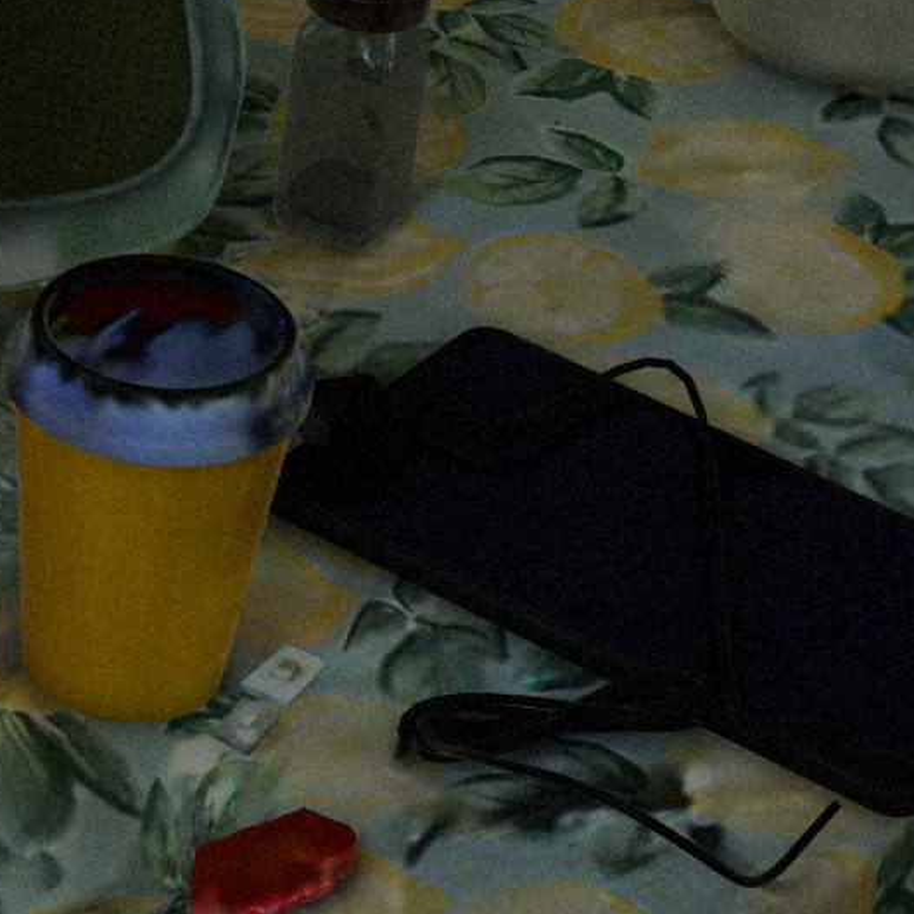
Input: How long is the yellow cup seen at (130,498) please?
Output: About 0.15 m
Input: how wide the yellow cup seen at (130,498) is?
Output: About 0.08 m
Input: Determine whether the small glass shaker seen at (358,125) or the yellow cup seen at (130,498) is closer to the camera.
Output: The yellow cup
